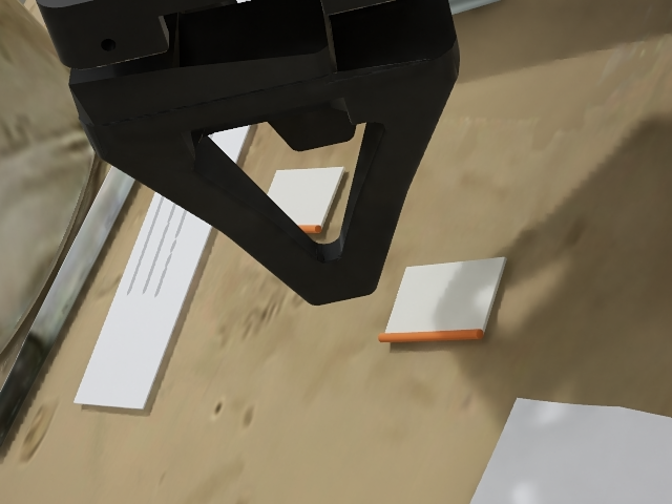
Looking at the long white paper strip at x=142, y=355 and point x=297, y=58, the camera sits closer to point x=297, y=58.
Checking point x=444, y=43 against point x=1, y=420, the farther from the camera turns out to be point x=1, y=420.
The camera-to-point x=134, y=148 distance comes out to 12 in.
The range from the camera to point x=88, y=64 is 11 in.
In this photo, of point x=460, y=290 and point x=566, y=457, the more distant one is point x=460, y=290.
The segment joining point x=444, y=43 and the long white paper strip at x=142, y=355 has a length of 10 in.
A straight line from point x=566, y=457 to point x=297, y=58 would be 4 in long.
